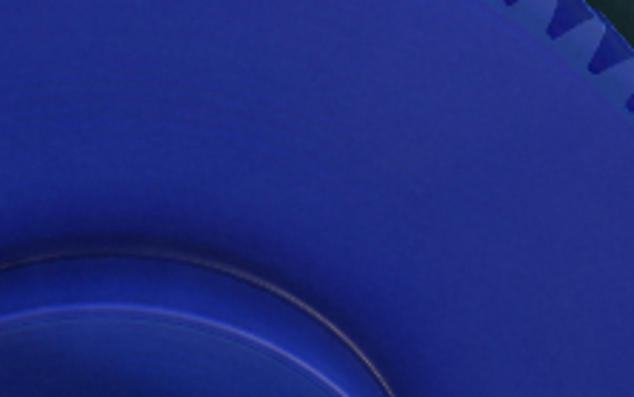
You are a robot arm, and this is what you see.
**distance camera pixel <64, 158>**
The depth is 13.0 centimeters.

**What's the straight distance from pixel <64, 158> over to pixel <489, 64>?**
Best guess: 3.5 centimeters.

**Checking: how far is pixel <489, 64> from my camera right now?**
13.0 centimeters or so.

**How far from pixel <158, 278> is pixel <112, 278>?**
The distance is about 0.4 centimeters.

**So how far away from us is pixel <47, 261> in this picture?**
13.3 centimeters from the camera.

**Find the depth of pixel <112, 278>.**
It's about 12.9 centimeters away.

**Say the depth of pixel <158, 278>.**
I'd say 13.0 centimeters.

